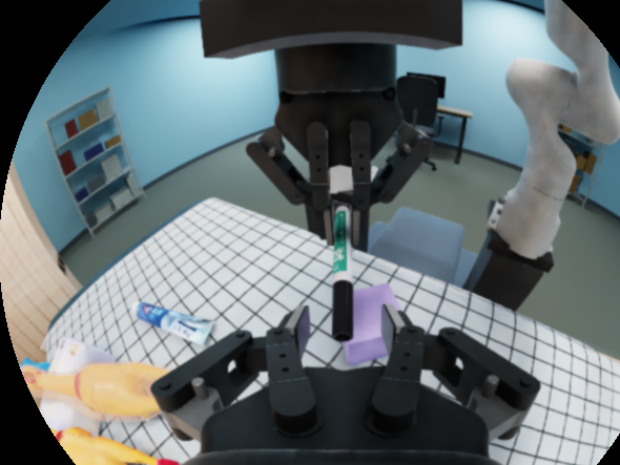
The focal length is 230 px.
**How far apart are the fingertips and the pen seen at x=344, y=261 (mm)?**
About 47 millimetres.

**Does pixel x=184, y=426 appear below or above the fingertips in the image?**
Below.

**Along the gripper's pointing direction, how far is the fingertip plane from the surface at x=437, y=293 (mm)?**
About 211 millimetres.

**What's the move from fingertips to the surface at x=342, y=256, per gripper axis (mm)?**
Left by 3 millimetres / up by 37 millimetres / forward by 38 millimetres.

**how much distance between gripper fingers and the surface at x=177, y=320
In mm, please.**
About 309 millimetres.

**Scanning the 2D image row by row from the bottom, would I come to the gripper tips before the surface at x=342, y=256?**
Yes.

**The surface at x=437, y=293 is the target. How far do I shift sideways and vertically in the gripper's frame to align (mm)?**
Right by 154 millimetres / down by 52 millimetres.

